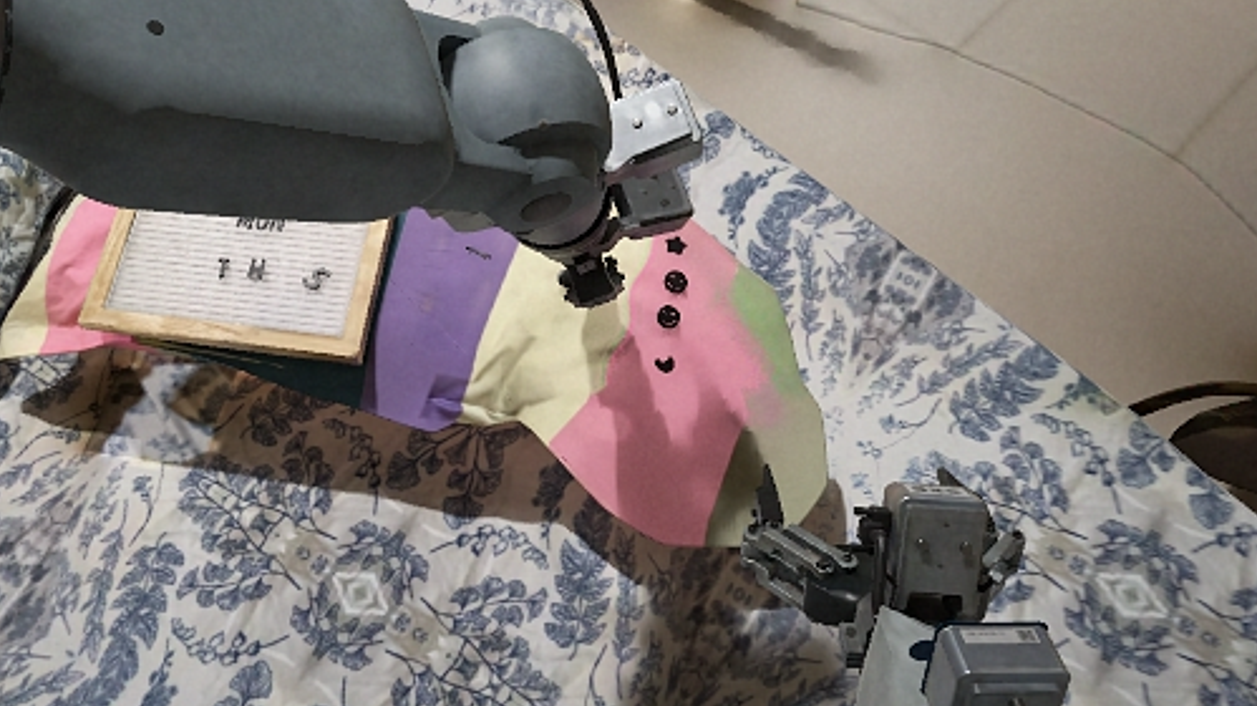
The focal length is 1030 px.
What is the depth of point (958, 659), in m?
0.39
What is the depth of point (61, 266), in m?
0.86
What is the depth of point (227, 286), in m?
0.82
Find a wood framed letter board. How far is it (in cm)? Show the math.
Location: (167, 291)
Edges: (101, 255), (377, 291)
Size in the image = √((377 - 101)² + (291 - 255)²) = 278 px
Physical size ≈ 23.1 cm
Distance from the camera = focal length × physical size / size in the image = 1030 × 23.1 / 278 = 85.6 cm
